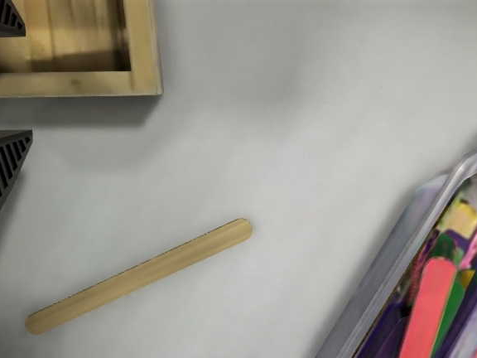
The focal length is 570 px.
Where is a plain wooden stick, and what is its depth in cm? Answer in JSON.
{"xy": [116, 289], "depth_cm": 24.7}
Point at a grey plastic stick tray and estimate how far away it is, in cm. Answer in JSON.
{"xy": [370, 287], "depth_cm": 22.2}
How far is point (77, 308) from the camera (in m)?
0.250
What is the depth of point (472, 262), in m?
0.196
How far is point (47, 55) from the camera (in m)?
0.231
